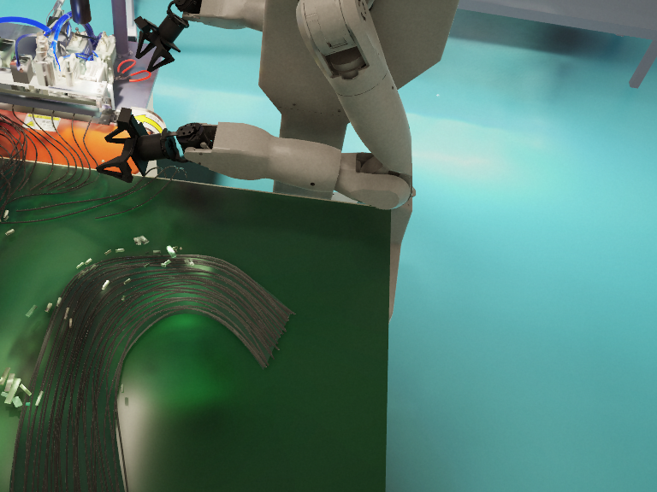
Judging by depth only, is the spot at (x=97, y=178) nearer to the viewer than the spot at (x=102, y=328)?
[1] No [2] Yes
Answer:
1
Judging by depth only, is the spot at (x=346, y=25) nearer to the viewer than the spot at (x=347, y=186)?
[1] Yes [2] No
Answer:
1
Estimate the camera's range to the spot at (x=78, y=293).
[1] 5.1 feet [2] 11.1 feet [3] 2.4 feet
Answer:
1
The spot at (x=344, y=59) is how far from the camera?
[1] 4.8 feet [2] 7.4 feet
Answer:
1
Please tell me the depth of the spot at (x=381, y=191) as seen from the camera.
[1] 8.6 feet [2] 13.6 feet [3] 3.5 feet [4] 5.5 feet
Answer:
4
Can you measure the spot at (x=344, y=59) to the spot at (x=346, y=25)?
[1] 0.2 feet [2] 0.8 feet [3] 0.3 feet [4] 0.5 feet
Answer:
3
